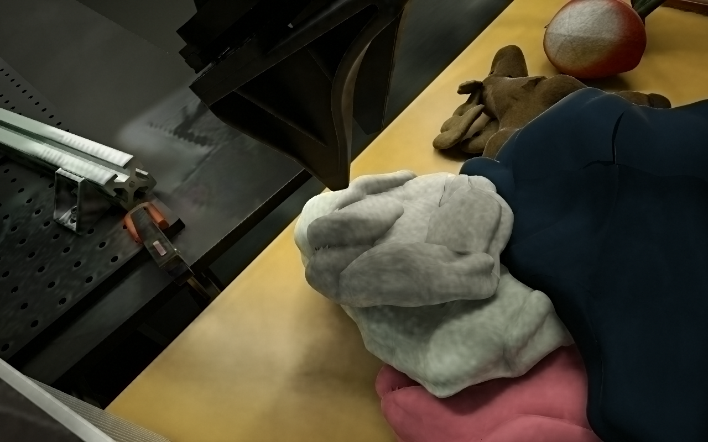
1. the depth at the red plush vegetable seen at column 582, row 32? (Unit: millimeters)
Around 395 mm.
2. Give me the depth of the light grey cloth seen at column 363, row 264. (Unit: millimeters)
Around 236 mm.
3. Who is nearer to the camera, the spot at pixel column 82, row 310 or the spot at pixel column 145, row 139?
The spot at pixel column 82, row 310.
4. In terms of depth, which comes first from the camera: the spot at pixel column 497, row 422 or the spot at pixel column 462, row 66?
The spot at pixel column 497, row 422.
